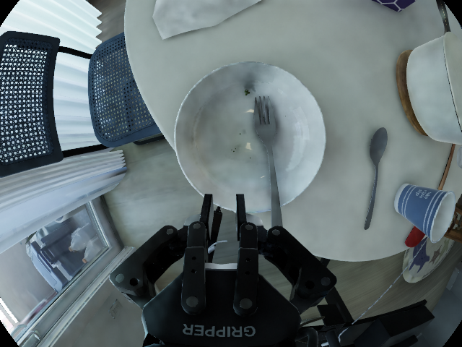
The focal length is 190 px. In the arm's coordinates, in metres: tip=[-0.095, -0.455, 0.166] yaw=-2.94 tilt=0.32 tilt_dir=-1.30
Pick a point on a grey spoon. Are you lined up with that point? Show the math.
Grey spoon: at (380, 145)
Going straight down, the gripper lands at: (228, 182)
Error right in the picture ≈ 0.255 m
Error up in the picture ≈ 0.057 m
Picture right, in the arm's axes = (cos(yaw), sin(yaw)) = (cos(-2.94), sin(-2.94)) = (-0.980, -0.200)
Picture up, in the arm's axes = (-sin(yaw), cos(yaw)) = (0.200, -0.980)
Move = error right · picture right + error up · picture up = 0.255 · (-0.980, -0.200) + 0.057 · (0.200, -0.980) = (-0.239, -0.107) m
New position = tip + move = (-0.095, -0.455) + (-0.239, -0.107) = (-0.334, -0.562) m
Distance to move = √((-0.239)² + (-0.107)²) = 0.262 m
Lined up (within 0.02 m)? 0.262 ≥ 0.02, so no
